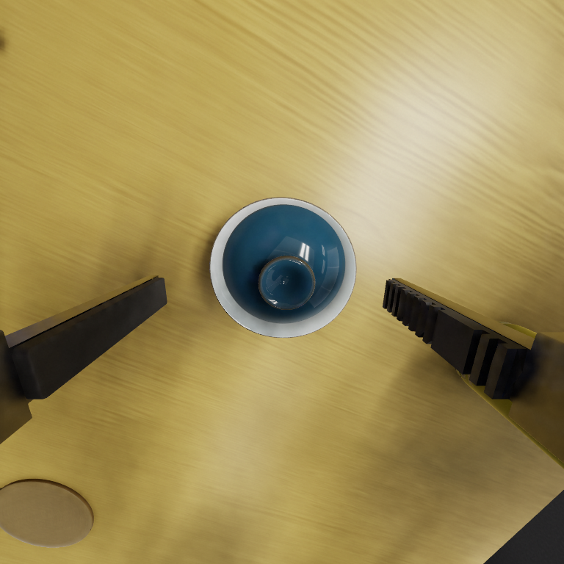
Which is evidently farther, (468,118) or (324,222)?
(468,118)

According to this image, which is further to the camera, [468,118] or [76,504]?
[76,504]

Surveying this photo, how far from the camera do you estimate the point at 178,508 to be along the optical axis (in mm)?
251

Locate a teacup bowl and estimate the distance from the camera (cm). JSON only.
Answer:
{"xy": [326, 316], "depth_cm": 14.2}

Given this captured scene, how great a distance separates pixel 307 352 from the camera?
202 millimetres

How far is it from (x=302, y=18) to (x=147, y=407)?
318 millimetres

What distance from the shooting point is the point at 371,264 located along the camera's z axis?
0.597 feet

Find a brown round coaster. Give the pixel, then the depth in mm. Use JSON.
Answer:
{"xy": [46, 501], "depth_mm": 239}

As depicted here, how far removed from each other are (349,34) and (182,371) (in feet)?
0.899

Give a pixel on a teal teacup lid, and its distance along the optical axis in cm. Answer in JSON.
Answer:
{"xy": [269, 250], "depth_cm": 11.7}

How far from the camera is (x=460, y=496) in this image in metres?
0.255

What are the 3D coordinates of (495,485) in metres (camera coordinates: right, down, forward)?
(0.233, 0.222, 0.252)

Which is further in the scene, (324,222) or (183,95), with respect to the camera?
(183,95)

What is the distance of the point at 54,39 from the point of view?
140 mm

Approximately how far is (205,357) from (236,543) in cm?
24.9

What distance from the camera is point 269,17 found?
5.49 inches

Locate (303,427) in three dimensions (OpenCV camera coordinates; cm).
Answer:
(2.1, 14.2, 22.5)

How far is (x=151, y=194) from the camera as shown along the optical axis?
16.5 centimetres

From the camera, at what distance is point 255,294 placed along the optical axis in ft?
0.413

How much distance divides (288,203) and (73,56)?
0.166m
